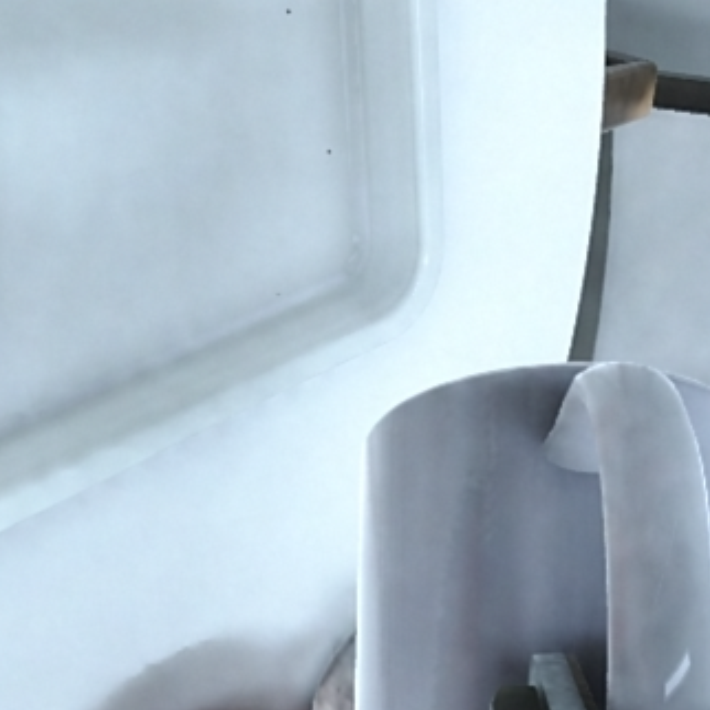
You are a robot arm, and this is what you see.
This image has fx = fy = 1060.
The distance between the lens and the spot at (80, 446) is 32.4 centimeters.
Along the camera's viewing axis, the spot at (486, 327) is 49.2 centimeters out.
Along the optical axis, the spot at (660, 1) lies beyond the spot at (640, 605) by 93.2 centimeters.
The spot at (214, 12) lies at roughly 34.2 centimeters from the camera.
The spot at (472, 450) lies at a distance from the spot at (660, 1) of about 97.7 centimeters.
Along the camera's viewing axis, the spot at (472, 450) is 18.9 centimeters out.
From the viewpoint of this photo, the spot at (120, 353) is 35.4 centimeters away.
